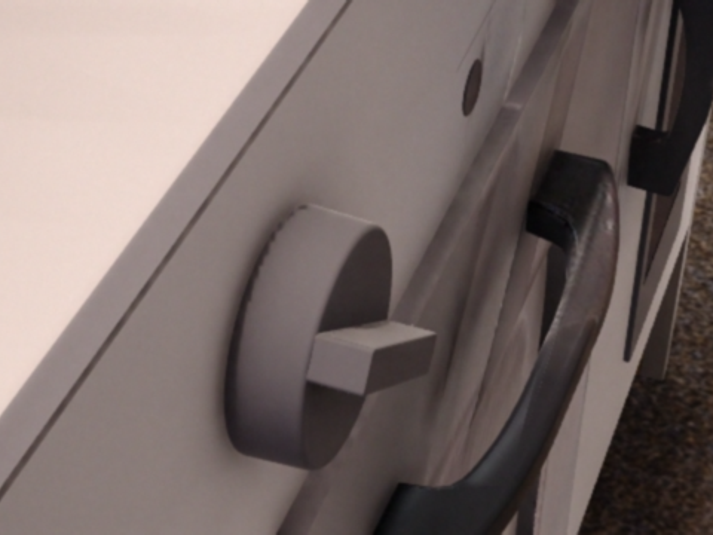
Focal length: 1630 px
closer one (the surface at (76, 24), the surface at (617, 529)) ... The surface at (76, 24).
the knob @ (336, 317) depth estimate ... 23 centimeters.
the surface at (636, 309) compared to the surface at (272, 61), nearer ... The surface at (272, 61).
